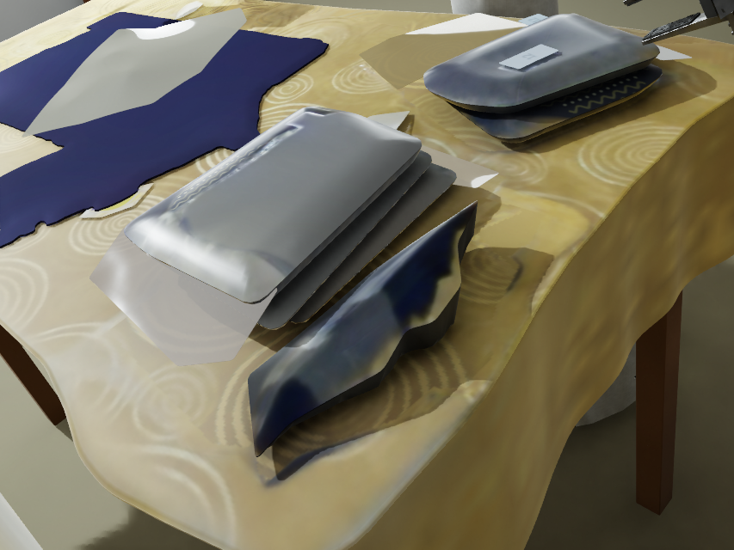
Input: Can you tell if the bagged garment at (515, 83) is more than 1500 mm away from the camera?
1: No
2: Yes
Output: 1
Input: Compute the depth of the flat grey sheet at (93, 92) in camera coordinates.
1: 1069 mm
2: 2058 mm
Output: 1
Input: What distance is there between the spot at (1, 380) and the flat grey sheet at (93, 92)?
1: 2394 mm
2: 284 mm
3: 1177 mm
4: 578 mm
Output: 3
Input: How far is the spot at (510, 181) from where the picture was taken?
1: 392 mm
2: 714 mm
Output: 2
